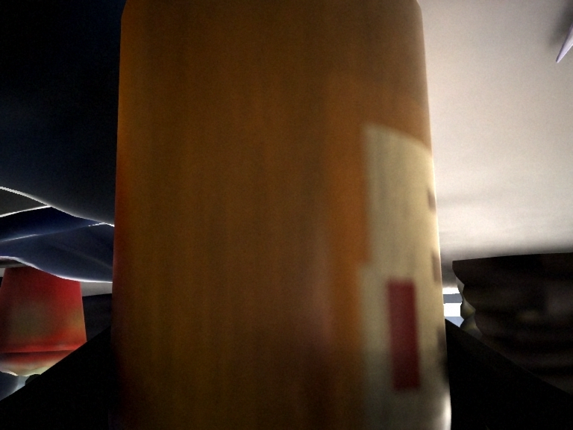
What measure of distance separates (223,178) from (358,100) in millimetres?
26

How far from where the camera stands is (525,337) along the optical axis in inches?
27.46

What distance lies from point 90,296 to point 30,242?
35.71 inches

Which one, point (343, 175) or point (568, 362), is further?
point (568, 362)

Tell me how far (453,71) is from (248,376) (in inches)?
7.12

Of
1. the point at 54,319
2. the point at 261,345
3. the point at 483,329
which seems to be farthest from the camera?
the point at 483,329

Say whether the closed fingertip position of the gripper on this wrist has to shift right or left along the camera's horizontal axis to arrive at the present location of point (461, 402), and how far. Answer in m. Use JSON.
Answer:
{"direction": "right", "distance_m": 0.036}

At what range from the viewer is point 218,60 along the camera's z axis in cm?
8.5

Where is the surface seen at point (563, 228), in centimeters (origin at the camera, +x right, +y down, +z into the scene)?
(28.1, 1.3, 53.4)

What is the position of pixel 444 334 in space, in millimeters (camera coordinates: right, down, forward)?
(29, 22, 96)

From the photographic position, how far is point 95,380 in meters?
0.093

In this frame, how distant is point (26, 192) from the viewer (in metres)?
0.186

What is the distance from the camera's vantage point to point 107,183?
171 millimetres

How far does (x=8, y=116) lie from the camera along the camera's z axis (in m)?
0.151

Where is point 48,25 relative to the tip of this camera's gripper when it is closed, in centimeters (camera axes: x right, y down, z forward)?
(-5.8, -7.5, 1.6)

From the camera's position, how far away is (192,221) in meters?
0.082

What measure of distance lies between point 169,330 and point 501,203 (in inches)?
15.87

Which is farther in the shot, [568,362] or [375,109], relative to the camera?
[568,362]

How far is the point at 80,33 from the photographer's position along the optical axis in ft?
0.454

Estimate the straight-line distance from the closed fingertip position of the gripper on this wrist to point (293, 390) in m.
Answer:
0.040

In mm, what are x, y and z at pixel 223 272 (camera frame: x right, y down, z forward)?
(-9, 9, 79)

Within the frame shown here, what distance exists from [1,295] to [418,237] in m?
0.702

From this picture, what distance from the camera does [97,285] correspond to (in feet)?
3.233

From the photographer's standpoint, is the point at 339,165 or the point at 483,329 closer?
the point at 339,165

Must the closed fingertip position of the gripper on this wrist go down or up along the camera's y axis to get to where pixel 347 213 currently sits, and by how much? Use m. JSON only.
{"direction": "up", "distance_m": 0.028}

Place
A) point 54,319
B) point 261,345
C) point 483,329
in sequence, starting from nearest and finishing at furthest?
point 261,345 → point 54,319 → point 483,329
